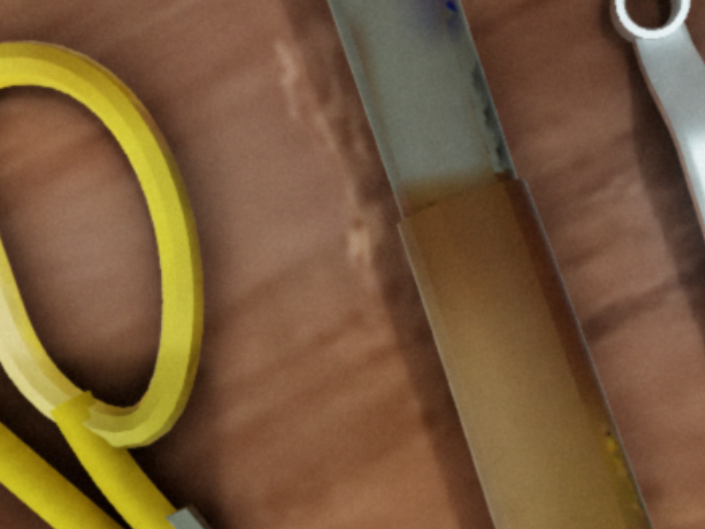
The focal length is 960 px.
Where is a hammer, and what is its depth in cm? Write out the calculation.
Pixel: (455, 226)
Edges: (446, 377), (582, 332)
Apparent span = sqrt((582 - 446)^2 + (377 - 332)^2) = 143 px
Real span: about 2.6 cm
Distance = focal length * real span / apparent span = 960 * 2.6 / 143 = 17.5 cm
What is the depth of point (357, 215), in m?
0.197
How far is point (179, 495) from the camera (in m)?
0.200
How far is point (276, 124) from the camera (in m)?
0.197
